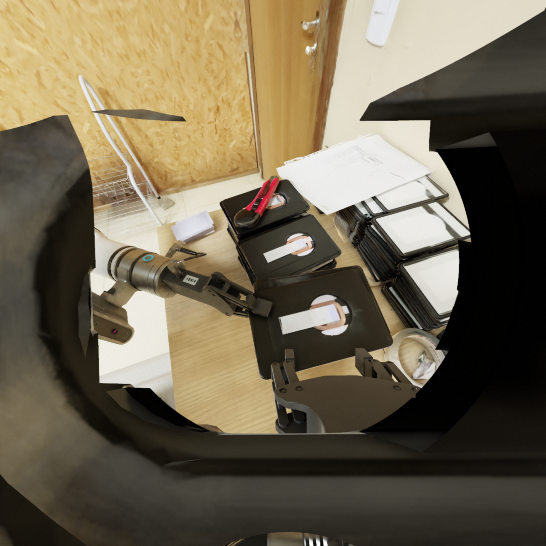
**Question:** how far the white paper sheets seen at (385,165) from the utility knife seen at (246,217)
I need it in m. Leave out the unit.
**Answer:** 0.366

**Question:** The white faced case seen at (416,234) to the white strip seen at (318,315), how far in m? Leave out the unit.
**Answer:** 0.277

**Question:** What's the depth of the white paper sheets seen at (385,165) in this frame in m? Leave out the unit.
**Answer:** 0.483

